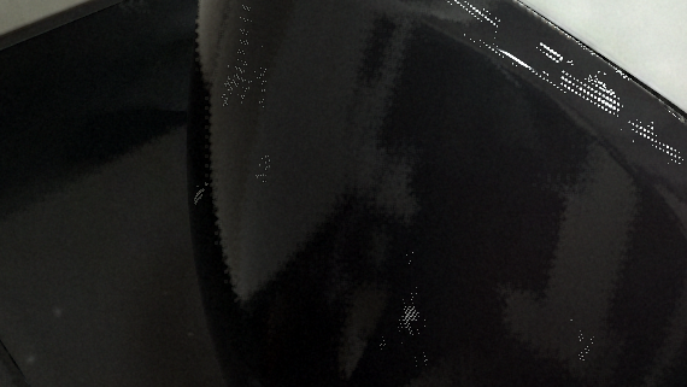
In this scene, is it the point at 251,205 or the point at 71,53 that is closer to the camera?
the point at 251,205

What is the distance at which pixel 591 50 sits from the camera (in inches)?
6.14

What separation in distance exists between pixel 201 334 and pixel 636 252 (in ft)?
1.135

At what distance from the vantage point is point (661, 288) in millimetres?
164

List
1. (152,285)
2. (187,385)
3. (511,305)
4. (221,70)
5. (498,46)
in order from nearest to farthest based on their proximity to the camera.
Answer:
(498,46), (511,305), (221,70), (187,385), (152,285)

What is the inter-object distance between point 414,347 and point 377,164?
0.172ft

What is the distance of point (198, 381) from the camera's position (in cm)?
43.3

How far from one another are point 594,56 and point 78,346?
39.3cm

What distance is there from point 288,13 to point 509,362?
4.05 inches

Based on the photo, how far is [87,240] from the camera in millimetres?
512

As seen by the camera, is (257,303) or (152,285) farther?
(152,285)

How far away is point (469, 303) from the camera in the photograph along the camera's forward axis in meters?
0.174

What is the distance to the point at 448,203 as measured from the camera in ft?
0.536

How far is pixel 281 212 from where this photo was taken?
192mm

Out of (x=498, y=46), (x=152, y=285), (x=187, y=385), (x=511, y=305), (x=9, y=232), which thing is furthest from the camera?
(x=9, y=232)

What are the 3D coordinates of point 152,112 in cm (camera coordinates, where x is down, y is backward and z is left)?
(-7.0, -61.5, 16.5)

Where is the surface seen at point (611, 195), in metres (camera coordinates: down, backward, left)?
(0.001, -0.153, -0.058)

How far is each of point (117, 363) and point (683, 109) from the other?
1.243 ft

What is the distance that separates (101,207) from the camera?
0.535m

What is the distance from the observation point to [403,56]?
15.6 cm

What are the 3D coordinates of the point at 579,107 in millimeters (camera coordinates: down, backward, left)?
(-18, -148, -49)

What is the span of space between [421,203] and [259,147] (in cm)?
5.0

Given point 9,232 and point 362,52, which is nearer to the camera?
point 362,52
